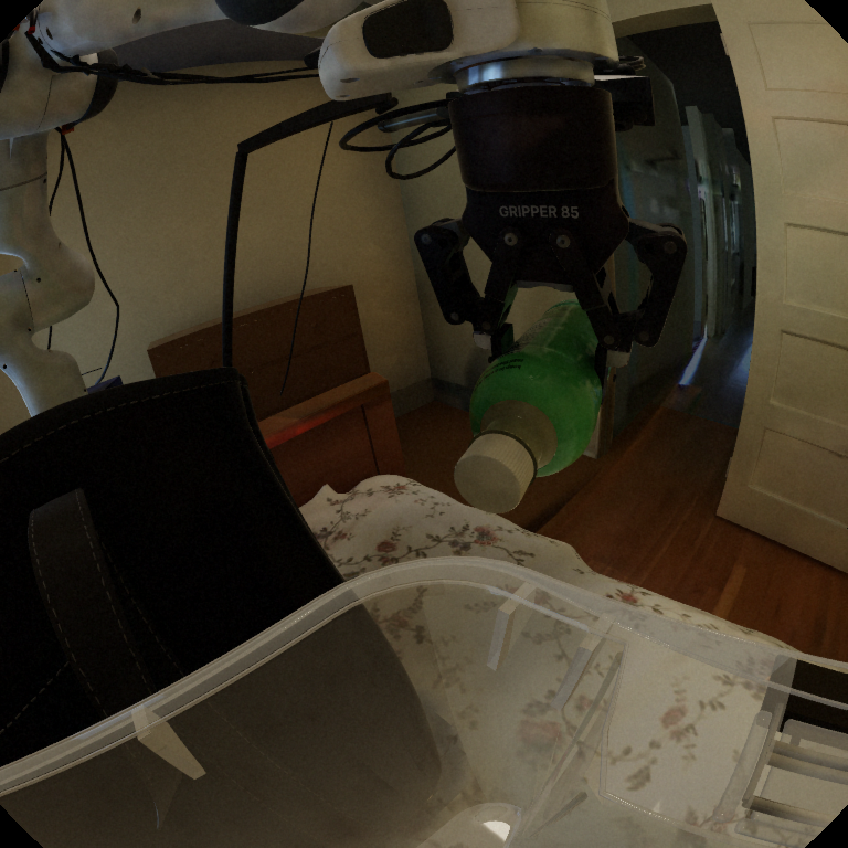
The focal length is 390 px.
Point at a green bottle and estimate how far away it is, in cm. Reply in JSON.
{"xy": [521, 388], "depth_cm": 17.0}
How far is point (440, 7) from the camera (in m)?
0.077
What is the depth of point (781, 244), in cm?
77.5
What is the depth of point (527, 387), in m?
0.169
